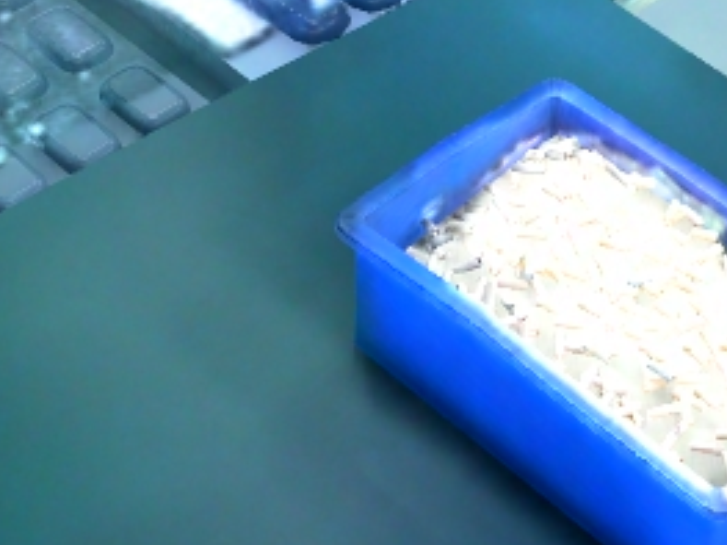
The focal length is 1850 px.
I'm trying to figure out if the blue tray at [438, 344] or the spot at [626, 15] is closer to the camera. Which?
The blue tray at [438, 344].

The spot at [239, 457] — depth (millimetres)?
621 millimeters.

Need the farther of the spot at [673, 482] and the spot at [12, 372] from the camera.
The spot at [12, 372].

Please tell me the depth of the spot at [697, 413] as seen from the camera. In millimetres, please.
578 millimeters.

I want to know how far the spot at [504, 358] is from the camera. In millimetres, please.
574 millimeters.

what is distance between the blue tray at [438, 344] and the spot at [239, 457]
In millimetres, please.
77 millimeters.

